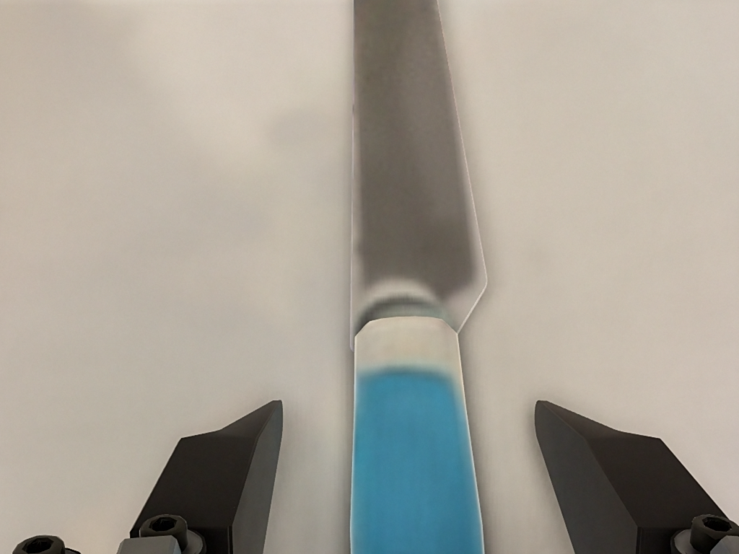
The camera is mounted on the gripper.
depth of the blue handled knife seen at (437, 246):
186 millimeters
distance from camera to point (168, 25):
216 millimeters
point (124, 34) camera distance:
215 millimeters
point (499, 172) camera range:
197 millimeters
